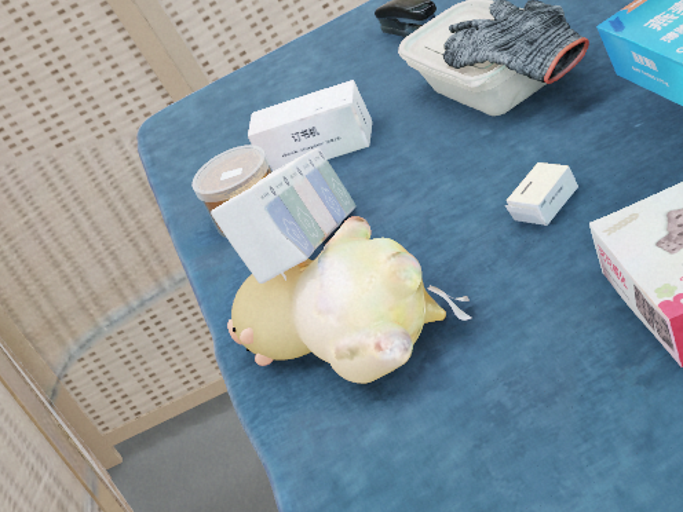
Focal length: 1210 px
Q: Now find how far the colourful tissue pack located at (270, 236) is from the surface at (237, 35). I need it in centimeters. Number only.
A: 104.8
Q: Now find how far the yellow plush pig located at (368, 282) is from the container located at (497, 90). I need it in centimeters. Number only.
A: 36.6
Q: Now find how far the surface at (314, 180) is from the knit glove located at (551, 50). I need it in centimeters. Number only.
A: 28.0
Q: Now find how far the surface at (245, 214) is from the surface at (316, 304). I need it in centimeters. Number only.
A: 9.5
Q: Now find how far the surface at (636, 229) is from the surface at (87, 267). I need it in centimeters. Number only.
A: 134.8
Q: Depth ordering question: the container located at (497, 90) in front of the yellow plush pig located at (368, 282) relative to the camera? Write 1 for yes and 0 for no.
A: 0
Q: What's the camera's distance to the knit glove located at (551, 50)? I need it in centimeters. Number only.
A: 122.0
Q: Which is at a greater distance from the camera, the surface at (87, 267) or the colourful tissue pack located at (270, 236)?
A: surface at (87, 267)
